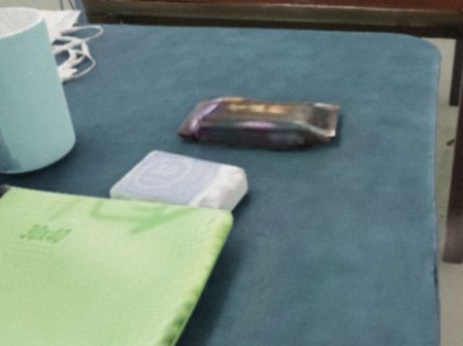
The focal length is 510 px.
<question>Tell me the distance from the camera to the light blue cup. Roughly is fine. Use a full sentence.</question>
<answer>From where the picture was taken, the light blue cup is about 33 cm away.</answer>
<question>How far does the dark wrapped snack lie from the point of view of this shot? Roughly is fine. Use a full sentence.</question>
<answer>Measured from the camera, the dark wrapped snack is 40 cm away.</answer>
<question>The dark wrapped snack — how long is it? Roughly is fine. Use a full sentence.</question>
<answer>The longest visible dimension of the dark wrapped snack is 12 cm.</answer>
